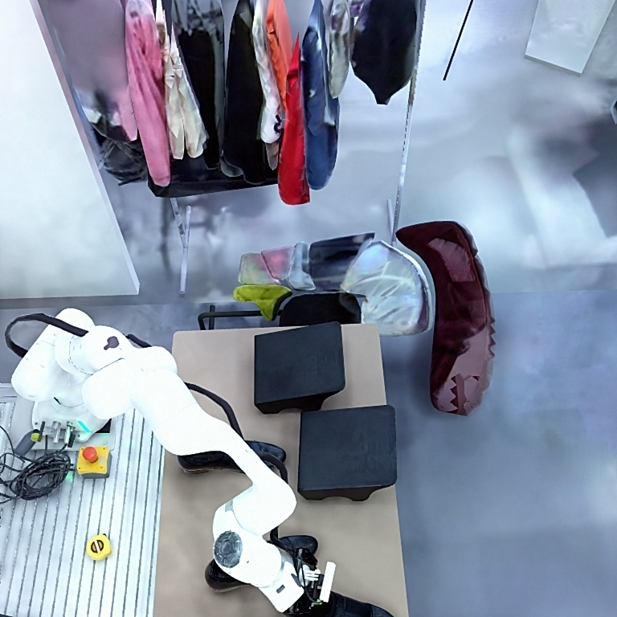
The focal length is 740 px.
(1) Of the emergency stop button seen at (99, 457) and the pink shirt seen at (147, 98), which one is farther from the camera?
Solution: pink shirt
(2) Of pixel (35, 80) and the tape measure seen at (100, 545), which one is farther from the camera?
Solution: pixel (35, 80)
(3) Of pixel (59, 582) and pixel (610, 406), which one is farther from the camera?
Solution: pixel (610, 406)
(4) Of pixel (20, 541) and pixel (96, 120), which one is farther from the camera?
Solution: pixel (96, 120)
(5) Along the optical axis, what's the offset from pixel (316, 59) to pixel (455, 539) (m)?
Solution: 0.56
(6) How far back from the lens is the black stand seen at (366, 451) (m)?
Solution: 1.84
